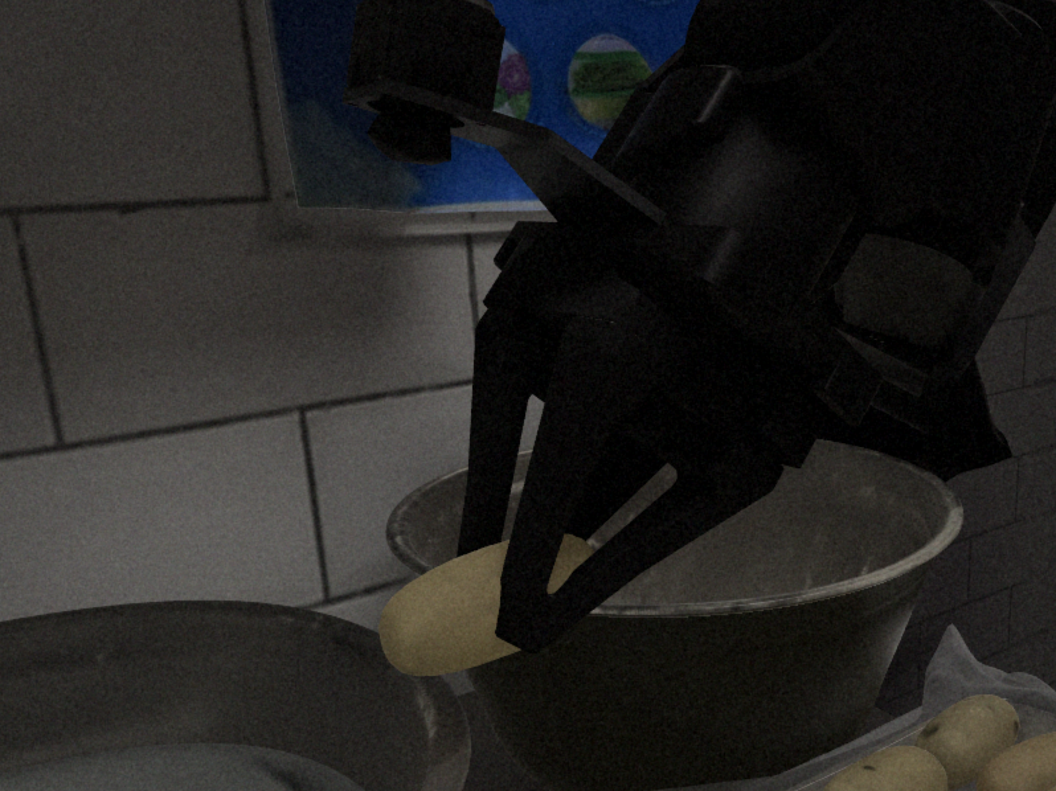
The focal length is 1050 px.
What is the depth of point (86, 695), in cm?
37.7
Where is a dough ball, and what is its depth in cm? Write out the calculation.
Location: (442, 605)
Edge pixels: (380, 640), (500, 600)
Size in the image = √((500 − 380)² + (640 − 600)²) = 126 px
Physical size ≈ 3.0 cm
Distance = focal length × physical size / size in the image = 1050 × 3.0 / 126 = 25.0 cm
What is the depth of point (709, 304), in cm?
26.0
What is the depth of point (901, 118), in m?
0.267
